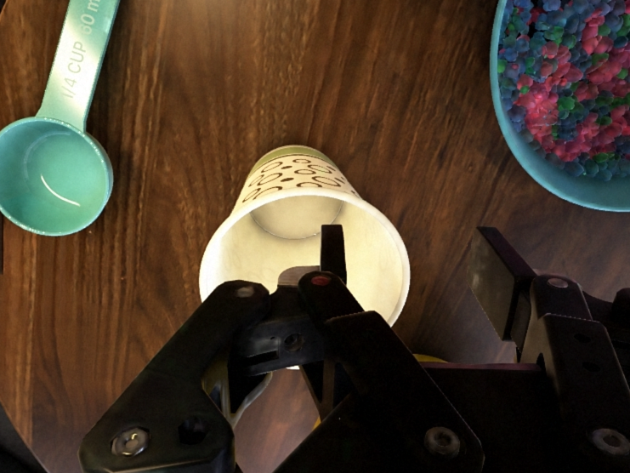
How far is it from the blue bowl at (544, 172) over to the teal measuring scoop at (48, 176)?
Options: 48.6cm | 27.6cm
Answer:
27.6cm
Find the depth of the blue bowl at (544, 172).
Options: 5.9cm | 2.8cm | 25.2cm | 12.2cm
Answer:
25.2cm
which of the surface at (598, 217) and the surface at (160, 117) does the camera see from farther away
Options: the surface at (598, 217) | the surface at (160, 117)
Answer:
the surface at (598, 217)
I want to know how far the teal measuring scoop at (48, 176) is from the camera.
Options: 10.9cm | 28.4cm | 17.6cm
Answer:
28.4cm
